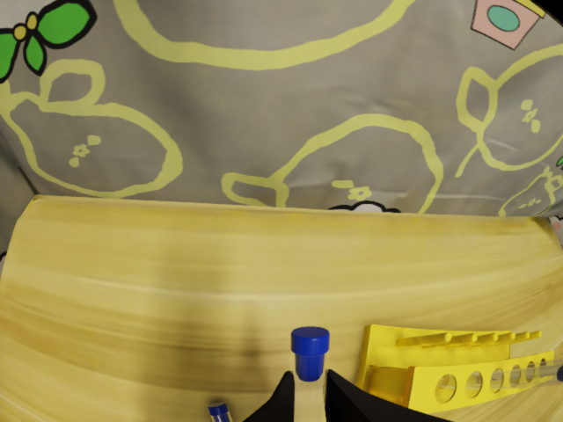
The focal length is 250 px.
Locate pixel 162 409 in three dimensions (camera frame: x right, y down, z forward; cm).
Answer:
(-10.2, 17.0, 15.3)

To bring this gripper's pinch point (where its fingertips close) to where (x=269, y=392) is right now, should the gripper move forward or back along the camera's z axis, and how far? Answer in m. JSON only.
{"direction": "forward", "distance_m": 0.081}

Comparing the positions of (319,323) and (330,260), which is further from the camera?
(330,260)

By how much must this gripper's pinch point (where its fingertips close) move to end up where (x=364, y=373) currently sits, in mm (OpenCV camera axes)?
(60, 65, 85)

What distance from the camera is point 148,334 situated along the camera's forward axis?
0.184 m

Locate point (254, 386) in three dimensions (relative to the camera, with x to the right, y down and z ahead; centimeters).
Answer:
(-2.3, 14.9, 17.8)

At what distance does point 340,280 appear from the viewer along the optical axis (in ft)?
0.774

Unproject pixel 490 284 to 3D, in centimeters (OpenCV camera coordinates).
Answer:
(28.8, 10.1, 25.4)

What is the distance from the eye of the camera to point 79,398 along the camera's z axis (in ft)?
0.443

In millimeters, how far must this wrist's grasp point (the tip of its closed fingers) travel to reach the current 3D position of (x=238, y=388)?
119

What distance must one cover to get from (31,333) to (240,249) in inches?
10.24

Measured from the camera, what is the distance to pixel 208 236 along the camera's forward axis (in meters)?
0.239

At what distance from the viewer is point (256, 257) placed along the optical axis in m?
0.236

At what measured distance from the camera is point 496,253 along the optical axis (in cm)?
28.1

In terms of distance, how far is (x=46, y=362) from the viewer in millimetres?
141

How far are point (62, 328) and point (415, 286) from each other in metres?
0.375

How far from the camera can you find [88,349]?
16.3 centimetres

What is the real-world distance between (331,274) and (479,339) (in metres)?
0.161

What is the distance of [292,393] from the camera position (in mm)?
67

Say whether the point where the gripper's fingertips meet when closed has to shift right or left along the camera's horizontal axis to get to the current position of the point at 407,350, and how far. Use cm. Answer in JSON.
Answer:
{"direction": "right", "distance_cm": 10.8}

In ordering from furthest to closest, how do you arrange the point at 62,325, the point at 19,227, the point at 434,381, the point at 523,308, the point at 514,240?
1. the point at 514,240
2. the point at 523,308
3. the point at 19,227
4. the point at 62,325
5. the point at 434,381

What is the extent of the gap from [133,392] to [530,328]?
526mm

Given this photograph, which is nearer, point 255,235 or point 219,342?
point 219,342

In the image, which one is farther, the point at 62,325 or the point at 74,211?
the point at 74,211

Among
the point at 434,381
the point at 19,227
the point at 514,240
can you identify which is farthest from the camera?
the point at 514,240

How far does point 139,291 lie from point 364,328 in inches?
8.45

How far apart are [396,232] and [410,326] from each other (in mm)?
109
